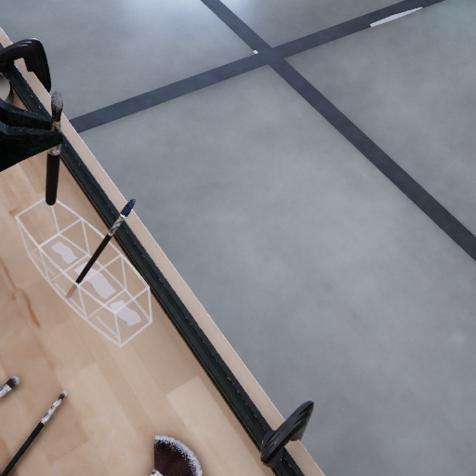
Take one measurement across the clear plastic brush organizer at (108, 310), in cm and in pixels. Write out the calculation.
Actual size ≈ 19.6 cm
Opposite edges: (25, 209), (144, 329)
Size in the image = √((144 - 25)² + (329 - 209)²) = 169 px
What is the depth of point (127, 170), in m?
1.894
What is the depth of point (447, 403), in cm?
151.5
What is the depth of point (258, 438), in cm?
64.9
